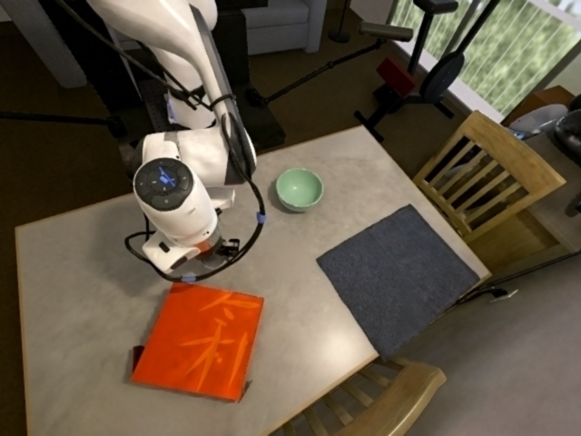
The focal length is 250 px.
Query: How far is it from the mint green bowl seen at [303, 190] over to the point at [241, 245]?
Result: 28.3 centimeters
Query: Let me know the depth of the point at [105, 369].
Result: 60.6 centimeters
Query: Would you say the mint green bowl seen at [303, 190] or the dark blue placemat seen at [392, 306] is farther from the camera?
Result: the mint green bowl
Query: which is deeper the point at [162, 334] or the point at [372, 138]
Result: the point at [372, 138]
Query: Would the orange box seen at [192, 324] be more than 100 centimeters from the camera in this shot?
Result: no
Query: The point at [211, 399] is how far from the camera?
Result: 58.7 centimeters
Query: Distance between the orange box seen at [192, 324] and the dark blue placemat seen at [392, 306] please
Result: 52.7 centimeters
